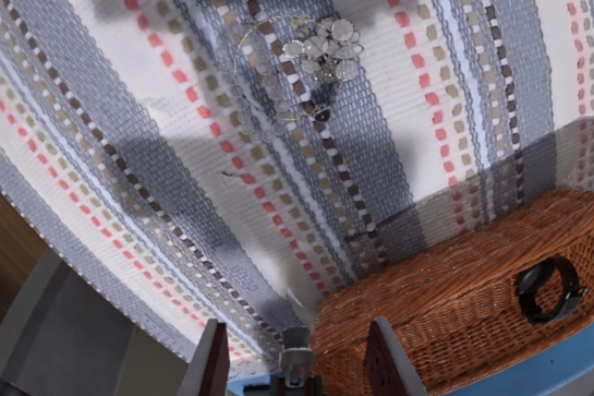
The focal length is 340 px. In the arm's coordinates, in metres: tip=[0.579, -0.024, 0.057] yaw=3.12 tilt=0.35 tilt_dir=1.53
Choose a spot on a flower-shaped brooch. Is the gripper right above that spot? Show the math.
Flower-shaped brooch: pixel (312, 48)
Going straight down, the gripper lands at: (296, 334)
Error right in the image: about 0.009 m
Error up in the image: about 0.082 m
Image right, in the arm's axes = (cos(yaw), sin(yaw)) = (cos(3.12), sin(3.12)) = (-1.000, 0.022)
Image up, in the arm's axes = (-sin(yaw), cos(yaw)) = (-0.022, -1.000)
Move = error right * image right + error up * image up = 0.009 * (-1.000, 0.022) + 0.082 * (-0.022, -1.000) = (-0.011, -0.082) m
Target = tip + move = (0.579, -0.024) + (-0.011, -0.082) = (0.568, -0.106) m
Distance to move = sqrt((-0.011)^2 + (-0.082)^2) = 0.083 m
Lined up (within 0.02 m)? 0.083 >= 0.02, so no
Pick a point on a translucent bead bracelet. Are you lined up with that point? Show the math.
Translucent bead bracelet: pixel (277, 130)
Going straight down, the gripper lands at: (296, 334)
Error right in the image: about -0.009 m
Error up in the image: about 0.035 m
Image right, in the arm's axes = (cos(yaw), sin(yaw)) = (cos(3.12), sin(3.12)) = (-1.000, 0.022)
Image up, in the arm's axes = (-sin(yaw), cos(yaw)) = (-0.022, -1.000)
Move = error right * image right + error up * image up = -0.009 * (-1.000, 0.022) + 0.035 * (-0.022, -1.000) = (0.008, -0.035) m
Target = tip + move = (0.579, -0.024) + (0.008, -0.035) = (0.587, -0.059) m
Distance to move = sqrt(0.008^2 + (-0.035)^2) = 0.036 m
Lined up (within 0.02 m)? 0.036 >= 0.02, so no
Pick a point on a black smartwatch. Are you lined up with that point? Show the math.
Black smartwatch: pixel (544, 268)
Going straight down, the gripper lands at: (296, 334)
Error right in the image: about 0.234 m
Error up in the image: about -0.074 m, ignoring height (the point only appears above the landing spot because of the viewpoint)
Image right, in the arm's axes = (cos(yaw), sin(yaw)) = (cos(3.12), sin(3.12)) = (-1.000, 0.022)
Image up, in the arm's axes = (-sin(yaw), cos(yaw)) = (-0.022, -1.000)
Move = error right * image right + error up * image up = 0.234 * (-1.000, 0.022) + (-0.074) * (-0.022, -1.000) = (-0.232, 0.079) m
Target = tip + move = (0.579, -0.024) + (-0.232, 0.079) = (0.347, 0.055) m
Distance to move = sqrt((-0.232)^2 + 0.079^2) = 0.245 m
Lined up (within 0.02 m)? 0.245 >= 0.02, so no
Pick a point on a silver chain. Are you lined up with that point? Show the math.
Silver chain: pixel (319, 110)
Going straight down, the gripper lands at: (296, 334)
Error right in the image: about 0.014 m
Error up in the image: about 0.050 m
Image right, in the arm's axes = (cos(yaw), sin(yaw)) = (cos(3.12), sin(3.12)) = (-1.000, 0.022)
Image up, in the arm's axes = (-sin(yaw), cos(yaw)) = (-0.022, -1.000)
Move = error right * image right + error up * image up = 0.014 * (-1.000, 0.022) + 0.050 * (-0.022, -1.000) = (-0.015, -0.050) m
Target = tip + move = (0.579, -0.024) + (-0.015, -0.050) = (0.564, -0.074) m
Distance to move = sqrt((-0.015)^2 + (-0.050)^2) = 0.052 m
Lined up (within 0.02 m)? 0.052 >= 0.02, so no
